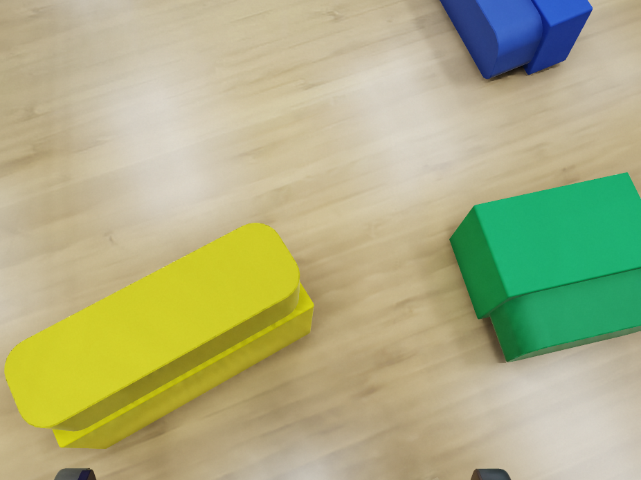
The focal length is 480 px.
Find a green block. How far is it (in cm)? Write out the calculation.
Pixel: (539, 241)
Endpoints: (538, 191), (573, 347)
Size in the image = √((573 − 538)² + (347 − 191)²) = 160 px
Real size ≈ 6.0 cm
Distance = focal length × real size / size in the image = 480 × 6.0 / 160 = 18.0 cm
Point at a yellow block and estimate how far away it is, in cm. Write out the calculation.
Pixel: (67, 376)
Endpoints: (21, 417), (299, 271)
Size in the image = √((299 − 21)² + (417 − 271)²) = 314 px
Real size ≈ 9.1 cm
Distance = focal length × real size / size in the image = 480 × 9.1 / 314 = 13.9 cm
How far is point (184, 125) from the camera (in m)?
0.234
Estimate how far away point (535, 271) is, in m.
0.176
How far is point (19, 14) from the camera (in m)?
0.255
